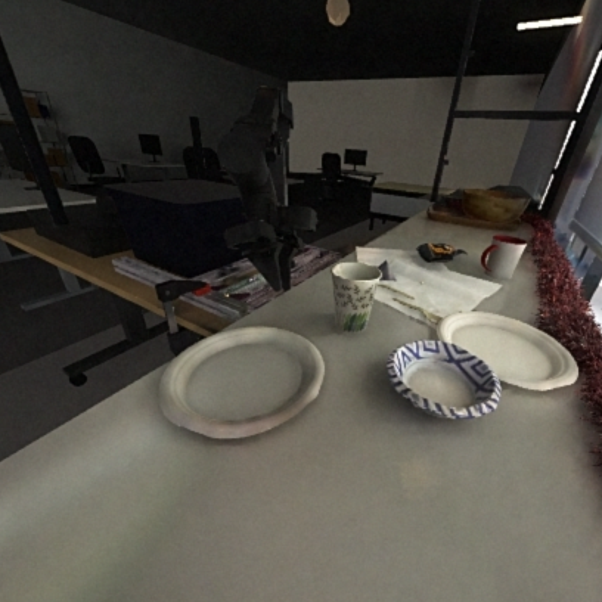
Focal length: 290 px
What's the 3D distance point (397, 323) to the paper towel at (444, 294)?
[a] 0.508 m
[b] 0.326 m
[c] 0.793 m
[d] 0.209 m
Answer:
d
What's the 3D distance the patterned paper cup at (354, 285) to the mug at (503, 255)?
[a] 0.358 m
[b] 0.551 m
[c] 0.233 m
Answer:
b
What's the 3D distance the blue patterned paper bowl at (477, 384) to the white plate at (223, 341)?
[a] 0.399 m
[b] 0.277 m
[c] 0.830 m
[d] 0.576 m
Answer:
a
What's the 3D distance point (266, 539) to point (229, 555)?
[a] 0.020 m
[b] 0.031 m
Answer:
b
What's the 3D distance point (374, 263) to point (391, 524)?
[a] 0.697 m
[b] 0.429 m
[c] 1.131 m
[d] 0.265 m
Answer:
a
